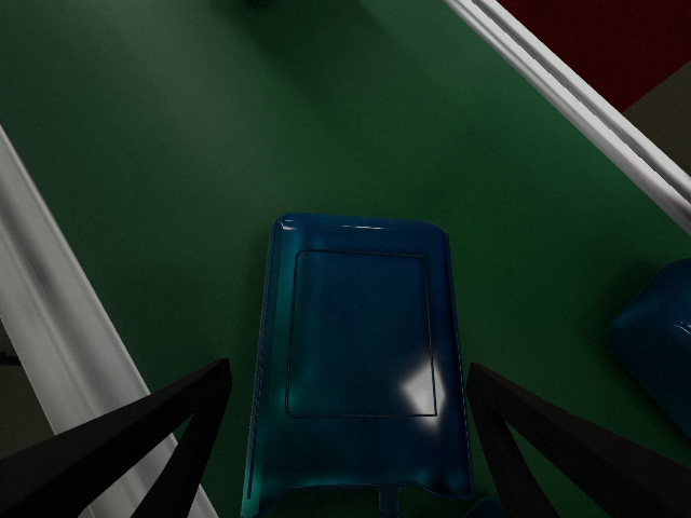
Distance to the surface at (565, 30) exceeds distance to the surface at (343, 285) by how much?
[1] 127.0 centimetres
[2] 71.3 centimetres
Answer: [2] 71.3 centimetres
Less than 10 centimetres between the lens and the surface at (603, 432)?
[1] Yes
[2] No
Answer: [1] Yes
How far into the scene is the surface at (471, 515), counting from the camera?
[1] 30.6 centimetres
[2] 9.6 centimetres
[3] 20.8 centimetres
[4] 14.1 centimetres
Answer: [4] 14.1 centimetres
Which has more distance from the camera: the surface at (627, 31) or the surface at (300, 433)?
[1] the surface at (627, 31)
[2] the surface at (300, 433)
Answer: [1] the surface at (627, 31)
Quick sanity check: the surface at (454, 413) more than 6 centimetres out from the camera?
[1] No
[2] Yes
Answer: [2] Yes
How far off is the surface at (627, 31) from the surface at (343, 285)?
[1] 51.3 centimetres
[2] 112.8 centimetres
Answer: [2] 112.8 centimetres
